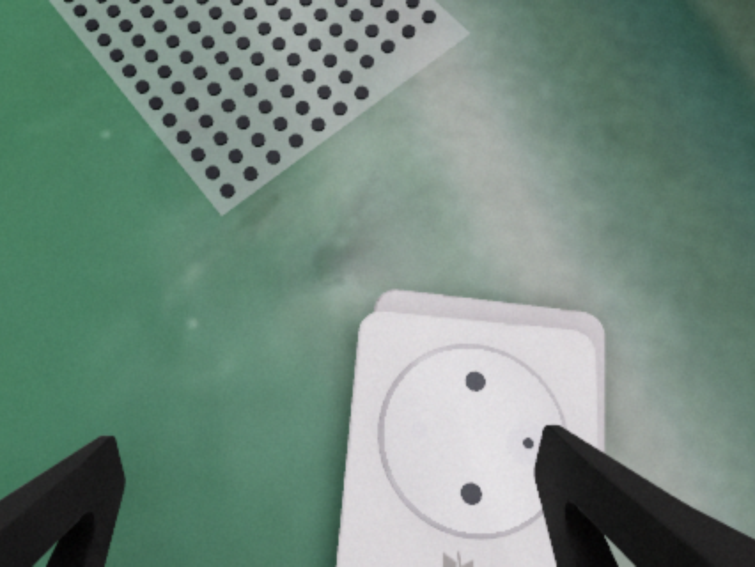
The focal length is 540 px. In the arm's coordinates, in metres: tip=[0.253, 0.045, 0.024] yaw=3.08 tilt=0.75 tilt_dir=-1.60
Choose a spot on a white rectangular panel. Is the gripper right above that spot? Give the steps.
White rectangular panel: pixel (397, 305)
Spot straight below the gripper: (334, 447)
Gap right in the picture ≈ 0.021 m
Gap up in the picture ≈ 0.043 m
Picture right, in the arm's axes = (cos(yaw), sin(yaw)) = (cos(3.08), sin(3.08)) = (-0.998, 0.062)
Picture up, in the arm's axes = (-sin(yaw), cos(yaw)) = (-0.062, -0.998)
Move = gap right × picture right + gap up × picture up = 0.021 × (-0.998, 0.062) + 0.043 × (-0.062, -0.998) = (-0.024, -0.042) m
New position = tip + move = (0.253, 0.045) + (-0.024, -0.042) = (0.229, 0.003) m
Length of the move = √((-0.024)² + (-0.042)²) = 0.048 m
Lined up (within 0.02 m)? 0.048 ≥ 0.02, so no
